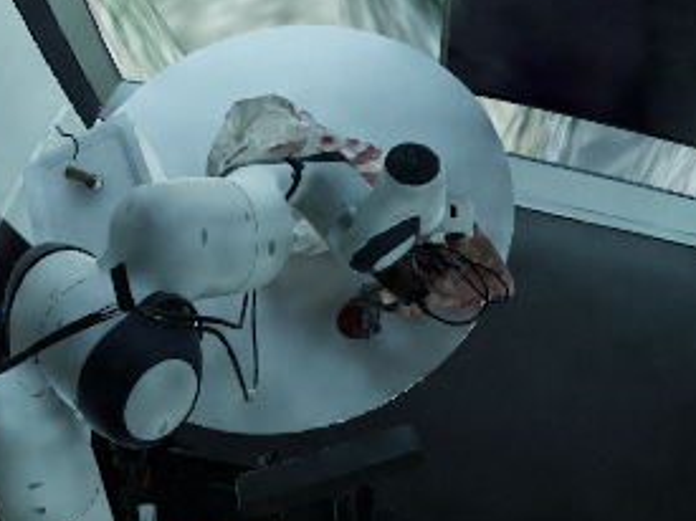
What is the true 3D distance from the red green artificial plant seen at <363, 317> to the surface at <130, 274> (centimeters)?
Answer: 58
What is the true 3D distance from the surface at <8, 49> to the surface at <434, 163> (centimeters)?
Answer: 173
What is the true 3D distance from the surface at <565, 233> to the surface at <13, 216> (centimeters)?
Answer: 200
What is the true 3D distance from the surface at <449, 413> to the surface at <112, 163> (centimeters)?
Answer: 117
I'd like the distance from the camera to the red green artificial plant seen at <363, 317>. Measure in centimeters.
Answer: 97
